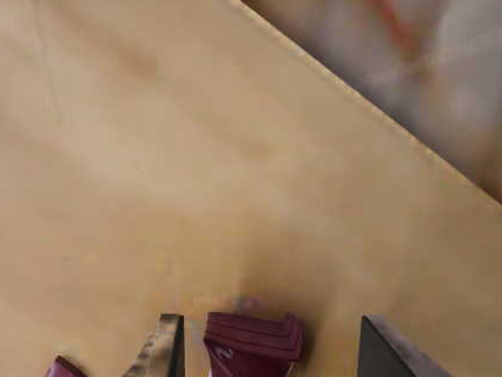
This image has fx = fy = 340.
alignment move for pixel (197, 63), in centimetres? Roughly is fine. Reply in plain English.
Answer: 2 cm left and 8 cm up should do it.
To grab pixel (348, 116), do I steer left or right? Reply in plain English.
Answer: Right, that's it.
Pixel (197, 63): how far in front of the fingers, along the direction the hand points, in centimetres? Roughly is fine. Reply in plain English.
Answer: I'd say 3 cm.
